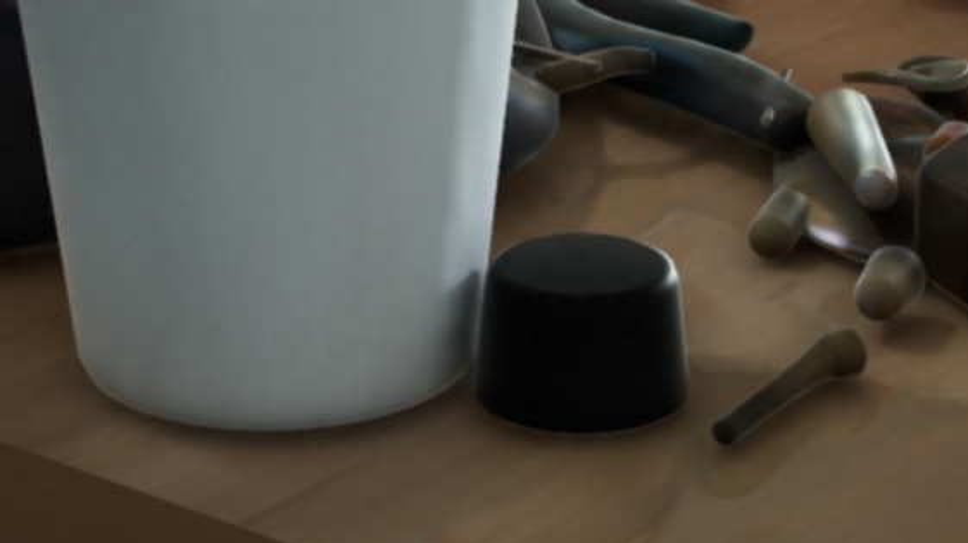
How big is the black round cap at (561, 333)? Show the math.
Physical size ~ 2.8 cm
Opposite edges: (478, 333), (685, 333)
Apparent size = 685 - 478 = 207 px
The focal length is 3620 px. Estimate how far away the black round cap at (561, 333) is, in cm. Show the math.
Depth = focal length * physical size / apparent size = 3620 * 2.8 / 207 = 49.0 cm
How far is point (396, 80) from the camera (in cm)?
45.8
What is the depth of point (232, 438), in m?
0.478
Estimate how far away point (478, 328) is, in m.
0.497
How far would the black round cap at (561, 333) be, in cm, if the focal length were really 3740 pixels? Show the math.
Depth = focal length * physical size / apparent size = 3740 * 2.8 / 207 = 50.6 cm
